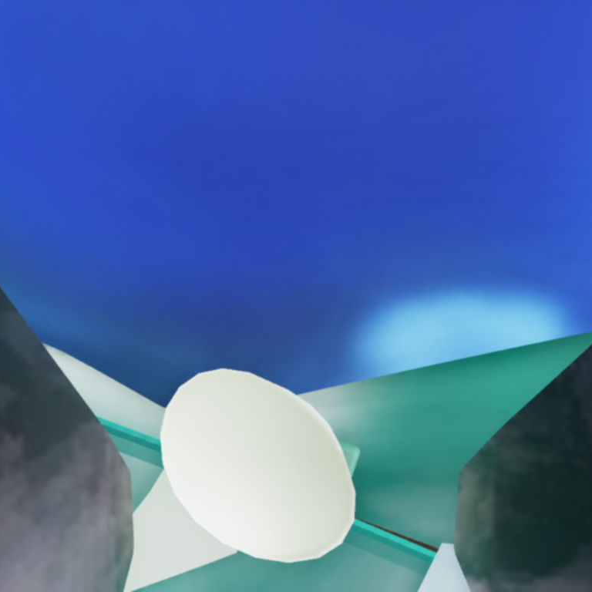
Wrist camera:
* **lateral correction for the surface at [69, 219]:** left
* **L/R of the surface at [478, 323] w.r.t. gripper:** right
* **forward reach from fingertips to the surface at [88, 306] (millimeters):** 52
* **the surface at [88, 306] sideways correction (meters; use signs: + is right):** -0.04
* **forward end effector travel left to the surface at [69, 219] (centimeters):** 6
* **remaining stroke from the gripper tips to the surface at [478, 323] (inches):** 2
